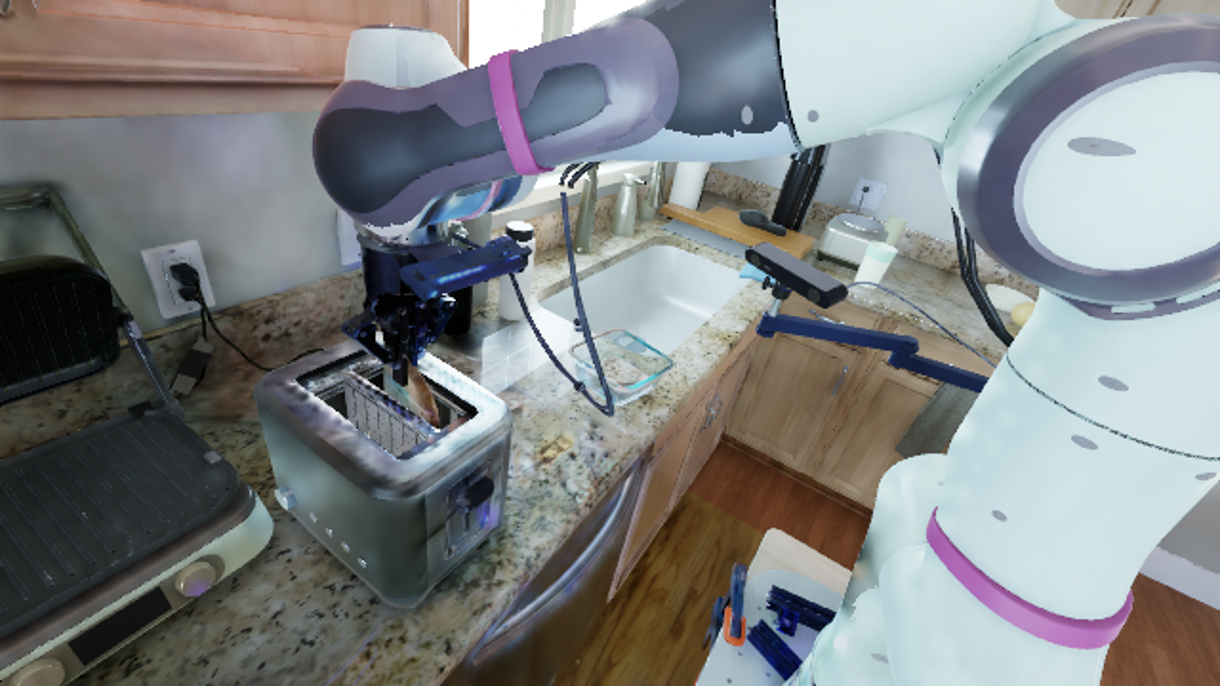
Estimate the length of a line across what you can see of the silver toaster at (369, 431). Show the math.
Actual span ≈ 31.5 cm
Edges: (295, 360), (484, 541)
Span in pixels = √((484 - 295)² + (541 - 360)²) = 262 px
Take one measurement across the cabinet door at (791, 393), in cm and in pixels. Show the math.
Actual span ≈ 33.4 cm
Edges: (749, 372), (831, 413)
Span in pixels = √((831 - 749)² + (413 - 372)²) = 92 px
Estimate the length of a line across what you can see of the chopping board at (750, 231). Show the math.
Actual span ≈ 55.7 cm
Edges: (667, 204), (809, 251)
Span in pixels = √((809 - 667)² + (251 - 204)²) = 150 px
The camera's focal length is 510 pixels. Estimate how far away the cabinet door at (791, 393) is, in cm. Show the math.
Distance = focal length · actual span / span in pixels = 510 · 33.4 / 92 = 185.2 cm
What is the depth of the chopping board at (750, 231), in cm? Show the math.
Distance = focal length · actual span / span in pixels = 510 · 55.7 / 150 = 189.4 cm
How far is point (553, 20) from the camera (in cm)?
125.4
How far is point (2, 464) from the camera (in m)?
0.55
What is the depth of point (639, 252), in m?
1.73
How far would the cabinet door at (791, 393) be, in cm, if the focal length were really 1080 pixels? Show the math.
Distance = focal length · actual span / span in pixels = 1080 · 33.4 / 92 = 392.1 cm
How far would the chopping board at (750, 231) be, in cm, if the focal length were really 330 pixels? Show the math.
Distance = focal length · actual span / span in pixels = 330 · 55.7 / 150 = 122.5 cm
